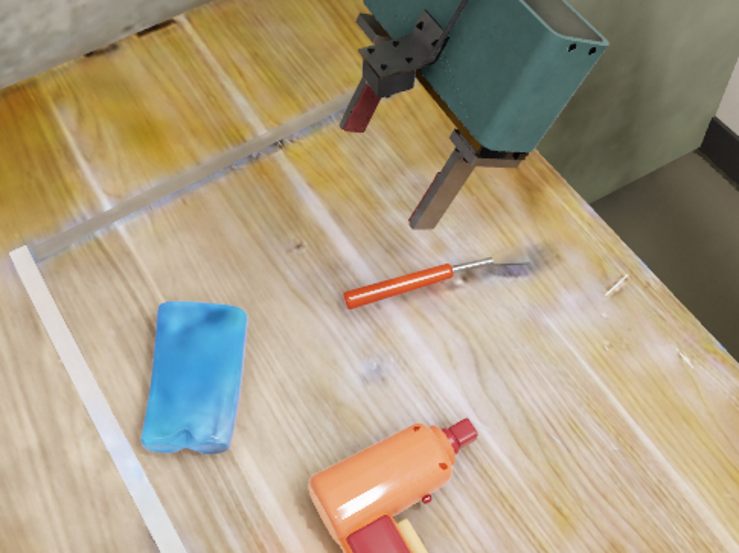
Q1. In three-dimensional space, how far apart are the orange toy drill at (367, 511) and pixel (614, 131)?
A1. 1275mm

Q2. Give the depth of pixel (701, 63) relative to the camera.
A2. 1768mm

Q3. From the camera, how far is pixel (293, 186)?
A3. 907mm

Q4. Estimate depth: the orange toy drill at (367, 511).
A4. 688mm

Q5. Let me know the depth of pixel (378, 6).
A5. 569mm

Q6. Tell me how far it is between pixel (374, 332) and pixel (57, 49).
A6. 484mm

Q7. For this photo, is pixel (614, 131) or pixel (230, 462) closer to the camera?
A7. pixel (230, 462)

